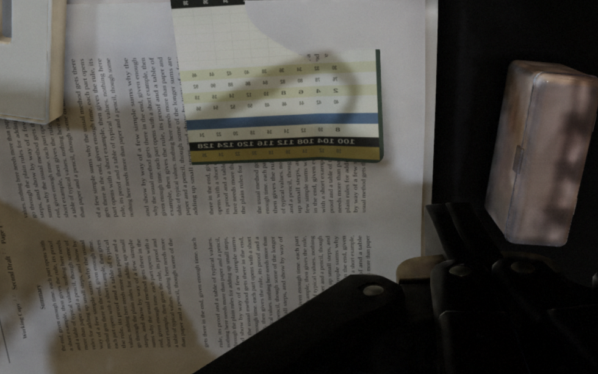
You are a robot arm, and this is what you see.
Operator: Give the depth of the small rectangular box @ (522, 202) relative to the camera.
Robot: 0.281 m.
Operator: At what distance from the camera does the striped printed card @ (230, 91) appear?
Robot: 0.309 m.
Operator: does the spot at pixel (30, 61) sit closer to the lens than the spot at pixel (10, 256) does
Write 1 for yes and 0 for no.
Robot: 1
Operator: From the camera, how far is the spot at pixel (124, 273)?
Robot: 0.346 m.
Operator: If I'm looking through this camera, how far away is the spot at pixel (353, 232)?
Robot: 0.330 m.
Operator: Camera-to-spot at pixel (90, 130) range?
Robot: 0.320 m.
Operator: depth from camera for the spot at pixel (348, 163)
Robot: 0.317 m.
